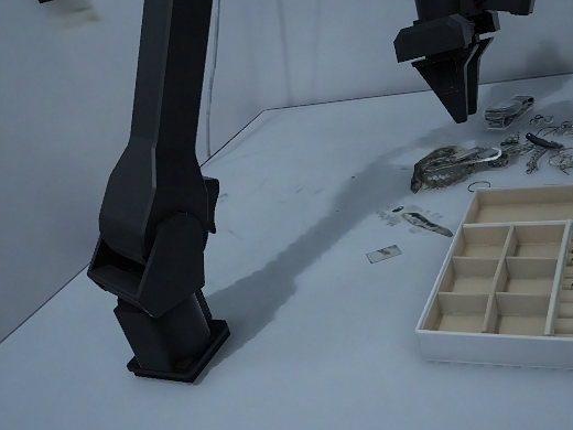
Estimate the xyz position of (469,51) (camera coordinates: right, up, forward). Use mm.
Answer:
(166, 147, 621)

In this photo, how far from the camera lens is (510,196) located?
614 millimetres

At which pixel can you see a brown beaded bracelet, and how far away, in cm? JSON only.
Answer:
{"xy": [449, 181], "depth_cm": 69.1}

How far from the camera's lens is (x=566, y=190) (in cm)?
59.0

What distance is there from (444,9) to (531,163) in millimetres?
174

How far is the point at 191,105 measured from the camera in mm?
494

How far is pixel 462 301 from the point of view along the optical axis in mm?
491

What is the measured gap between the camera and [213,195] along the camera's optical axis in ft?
1.653

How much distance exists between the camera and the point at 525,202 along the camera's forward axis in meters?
0.611

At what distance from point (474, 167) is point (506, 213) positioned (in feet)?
0.352

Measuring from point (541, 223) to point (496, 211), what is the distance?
7.8 centimetres

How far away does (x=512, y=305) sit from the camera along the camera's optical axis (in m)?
0.475

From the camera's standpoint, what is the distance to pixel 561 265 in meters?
0.481

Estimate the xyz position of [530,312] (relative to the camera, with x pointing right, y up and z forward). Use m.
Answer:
(0.174, -0.070, 0.471)
